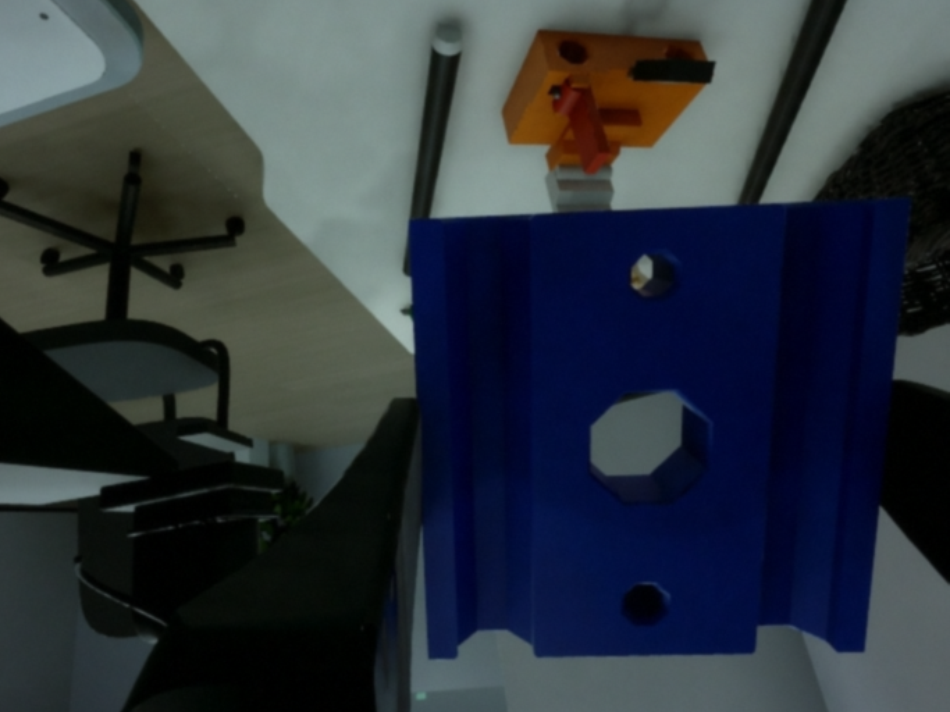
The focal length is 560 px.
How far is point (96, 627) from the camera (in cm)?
151.2
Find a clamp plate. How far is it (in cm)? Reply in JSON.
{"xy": [530, 394], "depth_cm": 10.7}
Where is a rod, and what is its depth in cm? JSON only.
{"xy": [801, 68], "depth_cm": 30.6}
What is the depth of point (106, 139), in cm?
134.1
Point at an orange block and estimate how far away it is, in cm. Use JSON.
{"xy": [570, 82], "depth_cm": 26.9}
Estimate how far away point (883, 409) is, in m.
0.105
